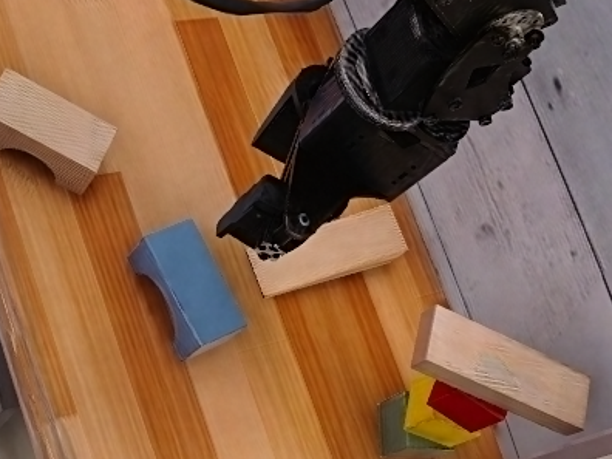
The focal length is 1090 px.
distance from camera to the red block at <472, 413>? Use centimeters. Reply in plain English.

About 51.7 centimetres from the camera.

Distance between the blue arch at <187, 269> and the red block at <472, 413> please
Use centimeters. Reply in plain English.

About 15.4 centimetres apart.

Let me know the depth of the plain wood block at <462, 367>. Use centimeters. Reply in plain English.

It's 49.2 centimetres away.

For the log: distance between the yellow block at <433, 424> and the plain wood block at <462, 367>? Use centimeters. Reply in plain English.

Close to 5.5 centimetres.

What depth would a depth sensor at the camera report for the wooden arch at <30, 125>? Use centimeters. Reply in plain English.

Around 52.4 centimetres.

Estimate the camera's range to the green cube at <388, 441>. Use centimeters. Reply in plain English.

56.7 centimetres.

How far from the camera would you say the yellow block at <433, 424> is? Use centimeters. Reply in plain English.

Somewhere near 53.4 centimetres.

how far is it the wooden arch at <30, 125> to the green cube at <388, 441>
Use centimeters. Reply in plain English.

24.2 centimetres

